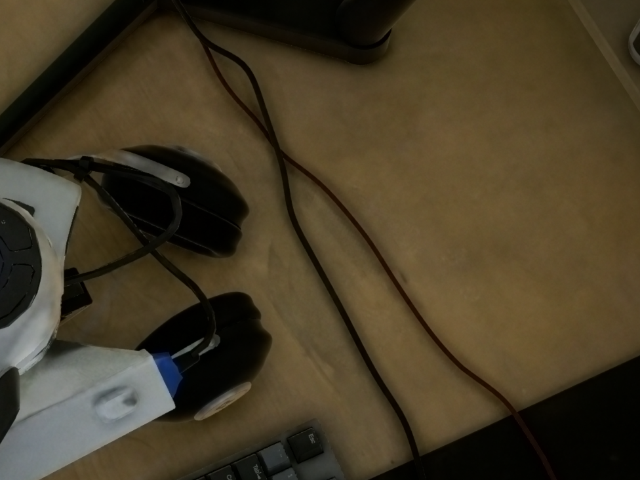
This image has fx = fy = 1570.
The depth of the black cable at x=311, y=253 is 116.4 cm.
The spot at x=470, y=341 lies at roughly 115.6 cm from the camera.
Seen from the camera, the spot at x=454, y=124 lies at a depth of 121.5 cm.
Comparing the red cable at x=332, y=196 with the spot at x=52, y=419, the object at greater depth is the red cable at x=332, y=196.
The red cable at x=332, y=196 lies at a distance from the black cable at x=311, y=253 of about 4.7 cm.
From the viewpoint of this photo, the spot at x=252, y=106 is 120.6 cm away.
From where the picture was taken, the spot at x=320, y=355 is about 114.3 cm away.
